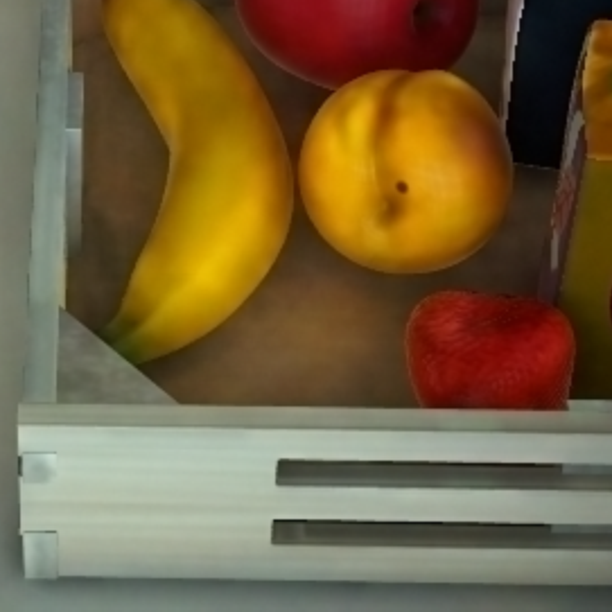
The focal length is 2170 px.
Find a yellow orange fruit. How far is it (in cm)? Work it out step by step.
Location: (448, 188)
Edge pixels: (298, 171), (512, 171)
Size in the image = 512 − 298 = 214 px
Physical size ≈ 6.2 cm
Depth = focal length × physical size ÷ size in the image = 2170 × 6.2 ÷ 214 = 62.9 cm
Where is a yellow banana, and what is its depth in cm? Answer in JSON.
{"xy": [204, 276], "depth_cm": 60.8}
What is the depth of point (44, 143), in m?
0.627
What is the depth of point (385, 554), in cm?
55.3
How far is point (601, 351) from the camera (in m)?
0.594
